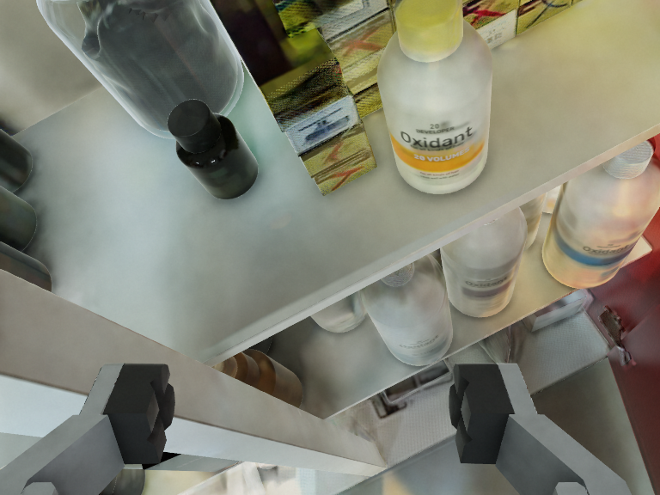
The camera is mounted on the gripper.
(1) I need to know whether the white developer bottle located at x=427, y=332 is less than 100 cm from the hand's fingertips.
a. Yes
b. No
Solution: a. Yes
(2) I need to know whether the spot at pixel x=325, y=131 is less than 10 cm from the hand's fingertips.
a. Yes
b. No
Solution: b. No
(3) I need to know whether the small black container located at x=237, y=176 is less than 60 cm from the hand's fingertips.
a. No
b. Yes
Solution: b. Yes
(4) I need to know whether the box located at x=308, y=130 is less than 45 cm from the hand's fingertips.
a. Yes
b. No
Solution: a. Yes
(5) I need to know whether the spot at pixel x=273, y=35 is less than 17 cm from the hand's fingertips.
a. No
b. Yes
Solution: a. No
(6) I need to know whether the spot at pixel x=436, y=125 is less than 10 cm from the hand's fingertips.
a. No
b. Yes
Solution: a. No
